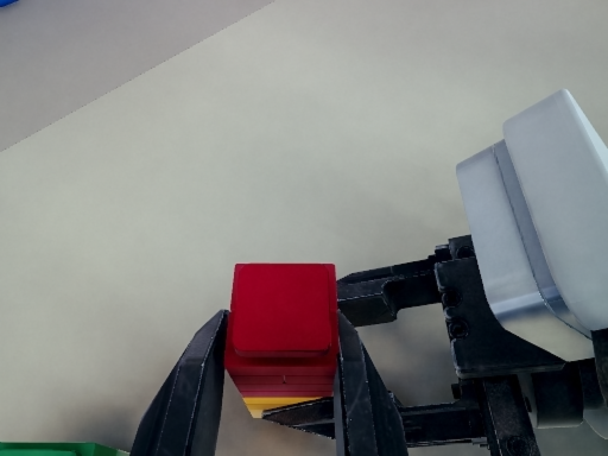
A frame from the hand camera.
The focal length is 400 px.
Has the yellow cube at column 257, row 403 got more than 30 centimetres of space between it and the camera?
no
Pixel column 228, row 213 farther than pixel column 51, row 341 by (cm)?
By about 4.4 centimetres.
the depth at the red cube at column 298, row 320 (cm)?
Depth: 11.0 centimetres.
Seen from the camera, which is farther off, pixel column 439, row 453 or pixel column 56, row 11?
Pixel column 56, row 11.
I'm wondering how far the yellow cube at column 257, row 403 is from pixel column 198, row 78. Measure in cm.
It's about 24.5 centimetres.
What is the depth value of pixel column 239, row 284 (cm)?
Looks like 11.6 centimetres.
